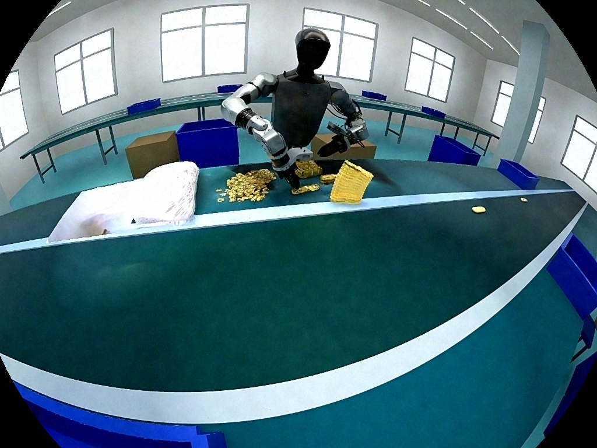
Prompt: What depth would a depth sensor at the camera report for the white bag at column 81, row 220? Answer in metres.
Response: 0.489 m.

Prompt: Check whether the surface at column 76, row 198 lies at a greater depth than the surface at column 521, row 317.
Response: Yep.

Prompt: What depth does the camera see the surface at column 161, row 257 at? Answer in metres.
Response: 0.460 m.

